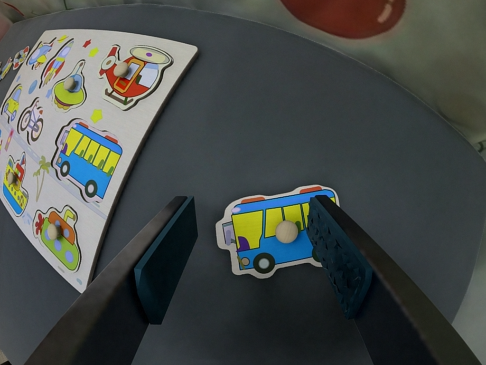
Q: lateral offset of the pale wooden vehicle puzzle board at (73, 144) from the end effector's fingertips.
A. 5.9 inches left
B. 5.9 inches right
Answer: A
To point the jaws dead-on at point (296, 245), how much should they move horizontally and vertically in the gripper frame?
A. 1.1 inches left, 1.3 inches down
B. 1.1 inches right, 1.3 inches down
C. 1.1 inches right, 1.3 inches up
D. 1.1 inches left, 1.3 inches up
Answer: B
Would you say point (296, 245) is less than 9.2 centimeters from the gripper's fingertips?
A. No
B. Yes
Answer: B
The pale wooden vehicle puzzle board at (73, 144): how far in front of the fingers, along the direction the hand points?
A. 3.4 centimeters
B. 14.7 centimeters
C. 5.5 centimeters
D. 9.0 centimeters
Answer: C
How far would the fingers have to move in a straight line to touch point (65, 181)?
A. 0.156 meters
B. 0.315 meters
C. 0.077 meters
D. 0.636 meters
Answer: A
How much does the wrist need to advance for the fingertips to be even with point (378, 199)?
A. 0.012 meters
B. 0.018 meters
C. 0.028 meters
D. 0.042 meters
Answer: D
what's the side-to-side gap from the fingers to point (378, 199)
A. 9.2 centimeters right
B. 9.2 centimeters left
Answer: A
